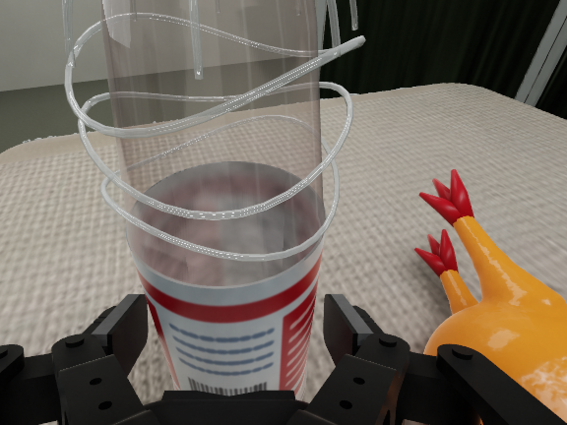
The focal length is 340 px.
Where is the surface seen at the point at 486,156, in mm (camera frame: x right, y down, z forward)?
(219, -61, 395)

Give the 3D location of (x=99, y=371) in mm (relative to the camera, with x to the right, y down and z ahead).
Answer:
(-42, 36, 72)

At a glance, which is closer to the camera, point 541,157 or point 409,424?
point 409,424

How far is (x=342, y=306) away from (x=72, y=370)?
91mm

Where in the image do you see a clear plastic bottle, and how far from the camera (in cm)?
(204,277), 8.0 cm

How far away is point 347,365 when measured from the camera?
0.267 ft

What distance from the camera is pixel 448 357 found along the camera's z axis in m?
0.097

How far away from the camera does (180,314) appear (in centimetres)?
9.1

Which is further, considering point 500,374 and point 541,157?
point 541,157

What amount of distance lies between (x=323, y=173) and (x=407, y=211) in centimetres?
9.0

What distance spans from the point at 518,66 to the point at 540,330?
961 millimetres

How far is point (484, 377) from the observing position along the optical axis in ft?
0.292

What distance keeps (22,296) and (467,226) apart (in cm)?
28.8

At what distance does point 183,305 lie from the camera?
8.7 cm

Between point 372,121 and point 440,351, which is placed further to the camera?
point 372,121

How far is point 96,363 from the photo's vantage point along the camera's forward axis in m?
0.075

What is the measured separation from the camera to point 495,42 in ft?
2.835

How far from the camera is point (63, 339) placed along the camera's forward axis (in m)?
0.093
